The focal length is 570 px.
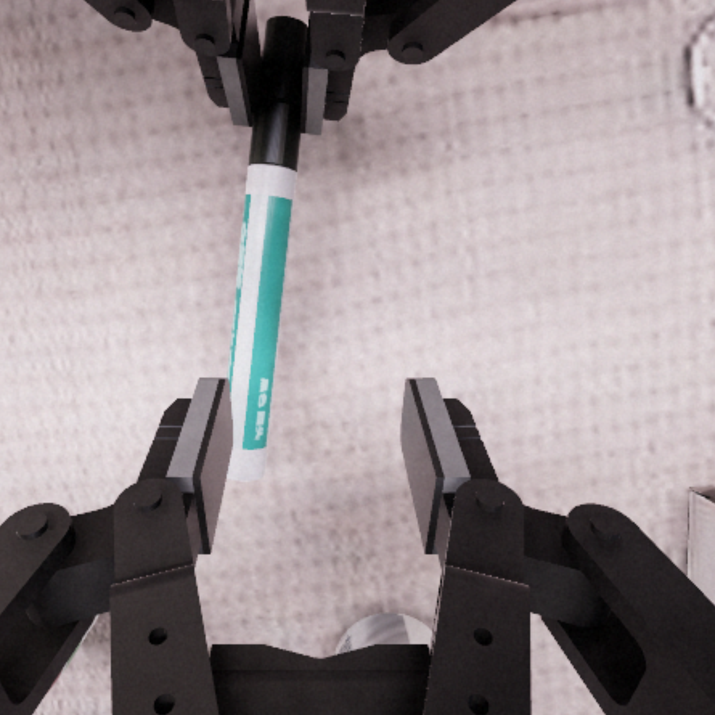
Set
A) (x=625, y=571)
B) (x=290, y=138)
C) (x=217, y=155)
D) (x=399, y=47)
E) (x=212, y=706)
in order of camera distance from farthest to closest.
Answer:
(x=217, y=155) > (x=290, y=138) > (x=399, y=47) > (x=625, y=571) > (x=212, y=706)

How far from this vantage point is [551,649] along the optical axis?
0.828ft

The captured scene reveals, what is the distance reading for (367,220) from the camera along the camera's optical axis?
22.3 centimetres

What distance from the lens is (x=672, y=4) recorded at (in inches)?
8.69

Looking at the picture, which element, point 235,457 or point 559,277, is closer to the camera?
point 235,457

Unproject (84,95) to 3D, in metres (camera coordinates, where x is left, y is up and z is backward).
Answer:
(0.104, 0.100, -0.209)

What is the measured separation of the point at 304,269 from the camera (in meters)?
0.223

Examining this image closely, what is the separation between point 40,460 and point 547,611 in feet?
0.666

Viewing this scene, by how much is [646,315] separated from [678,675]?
0.179 meters

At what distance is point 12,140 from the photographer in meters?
0.209

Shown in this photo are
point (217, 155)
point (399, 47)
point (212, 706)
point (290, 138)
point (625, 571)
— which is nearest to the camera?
point (212, 706)

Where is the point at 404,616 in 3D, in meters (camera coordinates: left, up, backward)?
(-0.019, -0.107, -0.241)

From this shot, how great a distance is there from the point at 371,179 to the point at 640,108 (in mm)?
105

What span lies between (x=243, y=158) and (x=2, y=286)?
0.355 feet

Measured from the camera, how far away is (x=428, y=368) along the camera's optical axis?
0.232m

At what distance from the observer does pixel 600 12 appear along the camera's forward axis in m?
0.219

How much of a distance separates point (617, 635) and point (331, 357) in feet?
0.472

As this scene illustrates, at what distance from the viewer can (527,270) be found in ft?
0.755

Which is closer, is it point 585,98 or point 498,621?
point 498,621

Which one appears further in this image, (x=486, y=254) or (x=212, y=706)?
(x=486, y=254)

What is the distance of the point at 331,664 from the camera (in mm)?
80

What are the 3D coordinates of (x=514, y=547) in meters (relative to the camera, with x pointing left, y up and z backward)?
(-0.026, -0.031, -0.097)

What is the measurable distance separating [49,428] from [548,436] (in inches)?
8.02
